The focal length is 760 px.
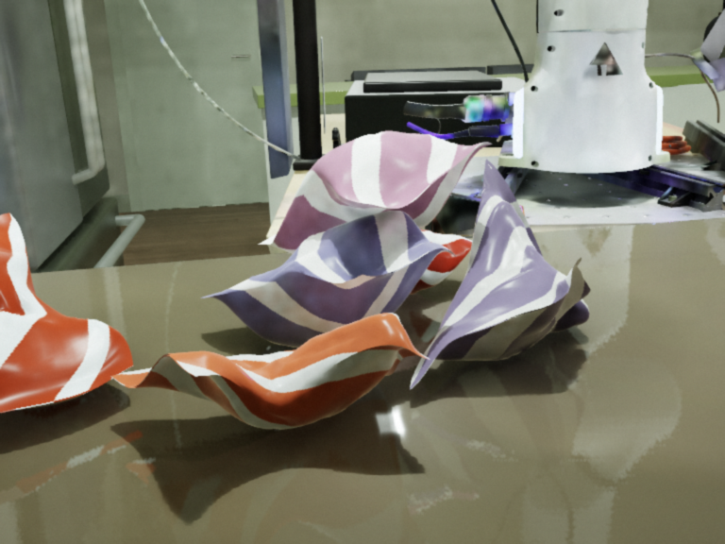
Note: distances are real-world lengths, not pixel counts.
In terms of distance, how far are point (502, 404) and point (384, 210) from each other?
88 millimetres

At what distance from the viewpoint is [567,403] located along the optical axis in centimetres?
26.3

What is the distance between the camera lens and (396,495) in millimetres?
214

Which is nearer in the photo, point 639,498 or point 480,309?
point 639,498

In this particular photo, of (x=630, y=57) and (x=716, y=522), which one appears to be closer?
(x=716, y=522)

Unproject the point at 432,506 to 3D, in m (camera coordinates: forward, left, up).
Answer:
(0.209, -0.019, -0.064)

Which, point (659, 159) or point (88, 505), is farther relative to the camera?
point (659, 159)

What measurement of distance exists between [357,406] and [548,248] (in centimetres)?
22.5

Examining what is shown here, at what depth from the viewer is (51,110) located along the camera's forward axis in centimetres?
157.6

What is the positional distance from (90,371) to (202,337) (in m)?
0.074

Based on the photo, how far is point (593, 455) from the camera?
0.231 meters

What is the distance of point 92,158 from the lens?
5.554 feet

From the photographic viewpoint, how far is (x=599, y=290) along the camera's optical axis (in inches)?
14.83

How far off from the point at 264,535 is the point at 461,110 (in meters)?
0.754

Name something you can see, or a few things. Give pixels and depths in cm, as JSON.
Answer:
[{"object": "black rectangular slab", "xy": [488, 83], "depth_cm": 128.4}, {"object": "purple striped snack packet", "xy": [508, 286], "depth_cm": 29.3}]

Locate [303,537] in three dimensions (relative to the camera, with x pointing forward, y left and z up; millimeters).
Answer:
(198, 15, -69)

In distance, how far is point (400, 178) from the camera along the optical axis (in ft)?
0.962

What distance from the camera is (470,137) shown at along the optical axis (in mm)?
1271
